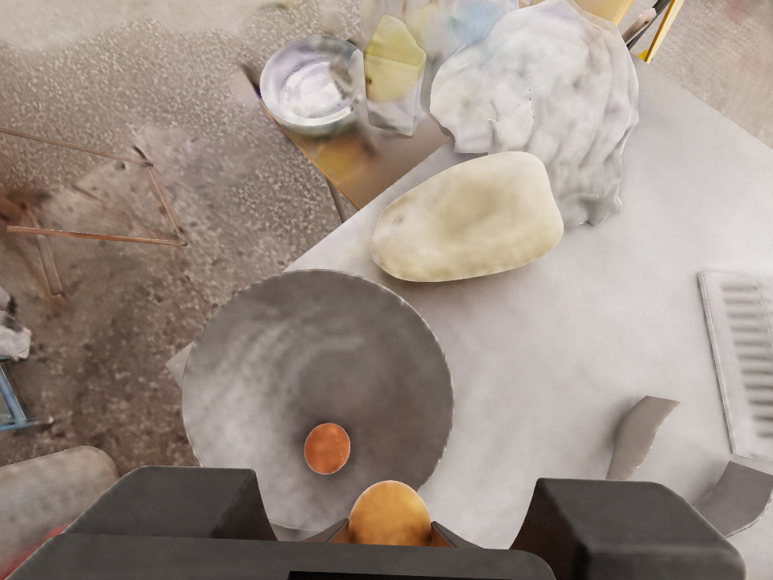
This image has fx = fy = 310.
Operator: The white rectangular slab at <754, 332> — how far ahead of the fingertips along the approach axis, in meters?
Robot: Approx. 0.15 meters.
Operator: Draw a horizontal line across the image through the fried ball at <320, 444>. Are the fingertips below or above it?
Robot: The fingertips appear below the fried ball at <320, 444> in the image.
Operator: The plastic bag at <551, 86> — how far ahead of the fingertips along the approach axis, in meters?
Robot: Approx. 0.20 meters.
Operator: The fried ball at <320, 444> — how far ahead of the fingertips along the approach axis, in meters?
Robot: Approx. 0.09 meters.
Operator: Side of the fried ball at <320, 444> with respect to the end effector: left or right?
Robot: Pretty sure it's left.
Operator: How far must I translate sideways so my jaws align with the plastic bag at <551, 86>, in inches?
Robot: It's 6 inches right.
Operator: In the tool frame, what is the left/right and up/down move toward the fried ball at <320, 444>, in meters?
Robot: You'd move 0.05 meters left and 0.03 meters down.
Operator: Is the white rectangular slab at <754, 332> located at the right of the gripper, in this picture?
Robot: yes
